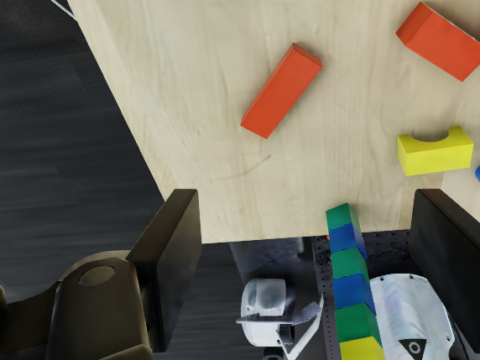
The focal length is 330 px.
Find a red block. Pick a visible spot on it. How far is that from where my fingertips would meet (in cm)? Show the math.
Where the fingertips would meet: at (304, 210), depth ≈ 10.8 cm
Red block: at (266, 117), depth ≈ 30.9 cm
Ahead = object depth - fingertip depth = 30.9 - 10.8 = 20.1 cm
Right of the fingertips ≈ -1.8 cm
Down from the fingertips ≈ -4.5 cm
Distance = √(ahead² + right² + down²) = √(20.1² + (-1.8)² + (-4.5)²) = 20.7 cm
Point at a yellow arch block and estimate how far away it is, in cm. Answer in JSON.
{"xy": [457, 142], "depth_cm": 30.8}
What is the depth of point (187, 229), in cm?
8.7
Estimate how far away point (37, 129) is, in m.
1.431
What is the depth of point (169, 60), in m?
0.293
